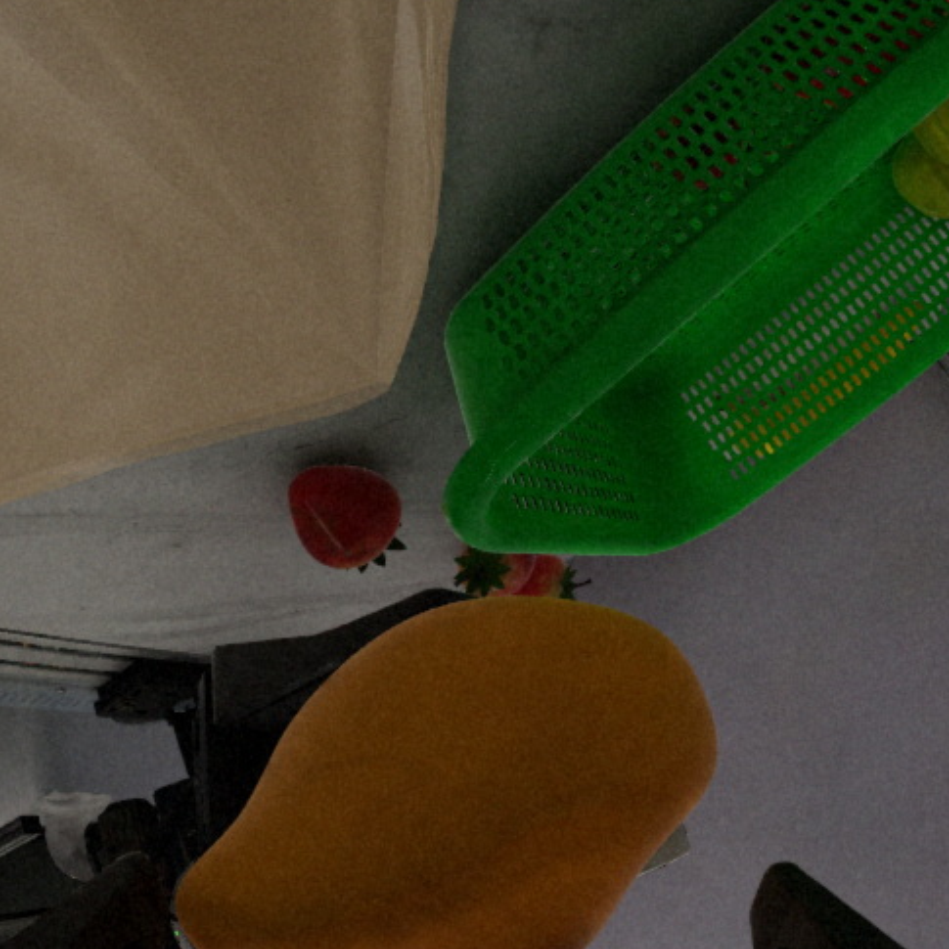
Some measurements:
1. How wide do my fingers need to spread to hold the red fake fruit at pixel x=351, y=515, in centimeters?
6.0 cm
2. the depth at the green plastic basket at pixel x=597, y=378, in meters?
0.224 m
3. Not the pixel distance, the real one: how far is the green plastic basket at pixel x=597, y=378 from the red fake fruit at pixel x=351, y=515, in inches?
7.6 in
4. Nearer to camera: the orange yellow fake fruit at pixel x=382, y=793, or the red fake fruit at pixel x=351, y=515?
the orange yellow fake fruit
